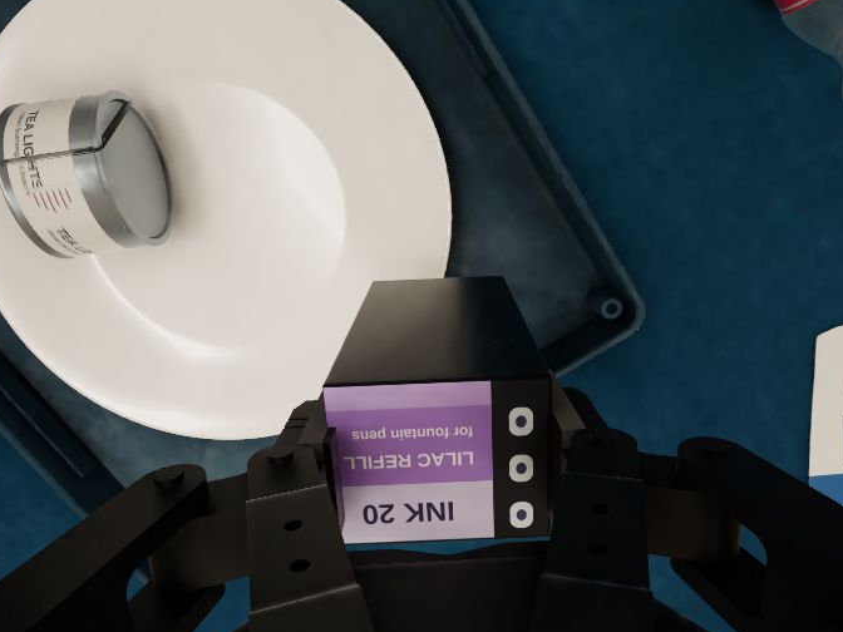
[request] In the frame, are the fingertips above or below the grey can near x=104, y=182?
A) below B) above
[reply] A
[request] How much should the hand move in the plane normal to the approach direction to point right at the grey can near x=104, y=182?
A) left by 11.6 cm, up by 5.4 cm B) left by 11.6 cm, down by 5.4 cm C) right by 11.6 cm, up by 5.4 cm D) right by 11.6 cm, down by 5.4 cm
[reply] A
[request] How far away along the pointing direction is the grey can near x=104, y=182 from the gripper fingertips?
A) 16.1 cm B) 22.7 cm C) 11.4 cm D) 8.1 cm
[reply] D
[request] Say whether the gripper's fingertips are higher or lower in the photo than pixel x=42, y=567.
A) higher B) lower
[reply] A
